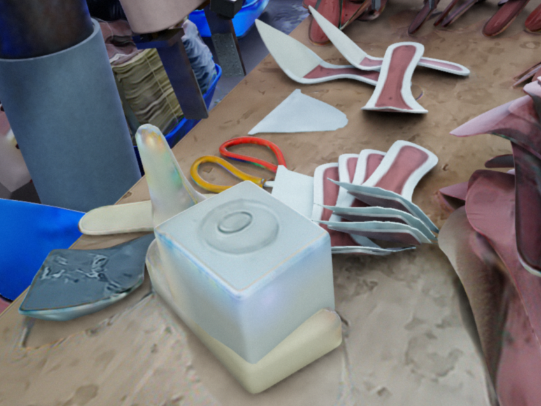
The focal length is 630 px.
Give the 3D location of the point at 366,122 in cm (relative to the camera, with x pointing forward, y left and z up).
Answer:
(83.7, -12.9, 10.8)

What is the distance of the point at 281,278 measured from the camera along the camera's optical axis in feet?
1.518

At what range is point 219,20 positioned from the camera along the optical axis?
652mm

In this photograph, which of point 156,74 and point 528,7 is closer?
point 528,7

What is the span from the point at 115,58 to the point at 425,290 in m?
1.528

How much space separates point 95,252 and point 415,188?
1.172 feet

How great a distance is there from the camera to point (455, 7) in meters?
1.118

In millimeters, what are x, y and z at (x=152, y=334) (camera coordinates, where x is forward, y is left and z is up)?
(577, 107, -119)

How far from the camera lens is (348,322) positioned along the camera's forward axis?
0.562 m

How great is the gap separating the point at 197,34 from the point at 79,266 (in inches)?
68.45

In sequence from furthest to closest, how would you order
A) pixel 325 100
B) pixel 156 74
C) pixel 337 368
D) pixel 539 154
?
pixel 156 74 → pixel 325 100 → pixel 337 368 → pixel 539 154

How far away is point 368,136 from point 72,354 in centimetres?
44.6

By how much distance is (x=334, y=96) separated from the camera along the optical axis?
90.3 cm

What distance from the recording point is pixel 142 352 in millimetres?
561

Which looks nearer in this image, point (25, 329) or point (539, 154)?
point (539, 154)

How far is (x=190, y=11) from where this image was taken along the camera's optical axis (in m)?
0.567

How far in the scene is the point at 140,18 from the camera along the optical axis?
0.541 metres

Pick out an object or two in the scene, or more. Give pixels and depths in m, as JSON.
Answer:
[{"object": "insole", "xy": [394, 178], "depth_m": 0.680}, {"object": "white container", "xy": [239, 235], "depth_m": 0.492}]
